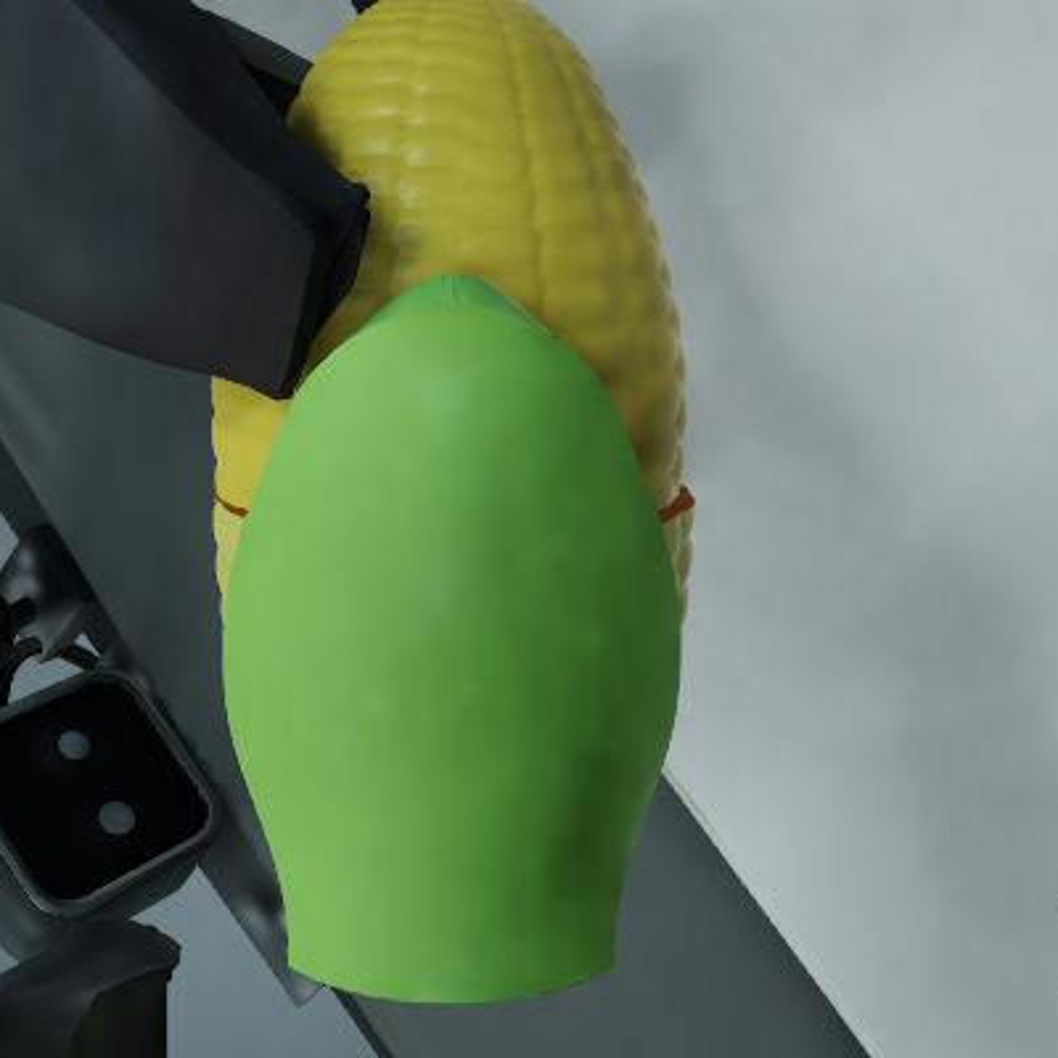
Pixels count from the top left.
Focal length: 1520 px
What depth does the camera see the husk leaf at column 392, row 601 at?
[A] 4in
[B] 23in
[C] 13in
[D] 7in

[A] 4in

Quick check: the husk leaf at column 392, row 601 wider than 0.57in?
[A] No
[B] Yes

[B] Yes

